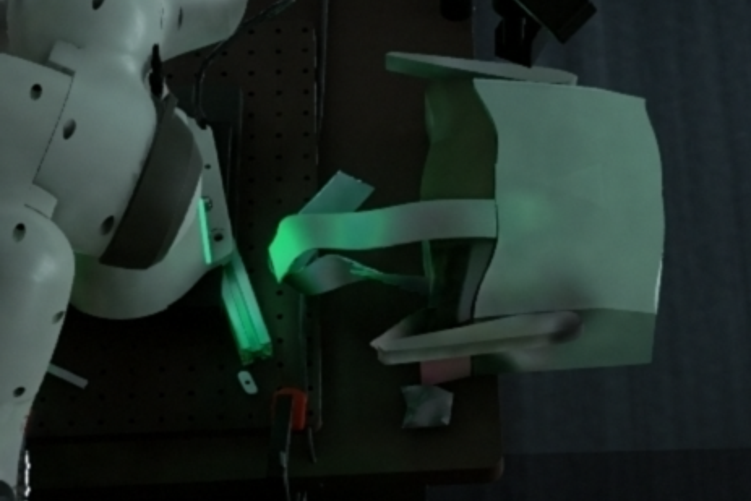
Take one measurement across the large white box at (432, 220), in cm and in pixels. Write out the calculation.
Actual span ≈ 31.7 cm
Opposite edges: (305, 207), (663, 245)
Span in the image = √((663 - 305)² + (245 - 207)²) = 360 px
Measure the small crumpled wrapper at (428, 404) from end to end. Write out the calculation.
Actual span ≈ 3.7 cm
Opposite edges: (407, 406), (450, 404)
Span in the image = √((450 - 407)² + (406 - 404)²) = 43 px
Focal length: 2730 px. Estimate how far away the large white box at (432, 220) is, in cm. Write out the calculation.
Distance from the camera = focal length × actual span / span in the image = 2730 × 31.7 / 360 = 240.4 cm
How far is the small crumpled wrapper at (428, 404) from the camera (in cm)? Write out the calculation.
Distance from the camera = focal length × actual span / span in the image = 2730 × 3.7 / 43 = 234.9 cm
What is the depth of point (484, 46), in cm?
362.8
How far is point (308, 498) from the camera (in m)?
3.051
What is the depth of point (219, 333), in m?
2.371
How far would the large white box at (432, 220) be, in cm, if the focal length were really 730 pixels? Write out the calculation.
Distance from the camera = focal length × actual span / span in the image = 730 × 31.7 / 360 = 64.3 cm
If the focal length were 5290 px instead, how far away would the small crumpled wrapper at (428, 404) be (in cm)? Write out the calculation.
Distance from the camera = focal length × actual span / span in the image = 5290 × 3.7 / 43 = 455.2 cm
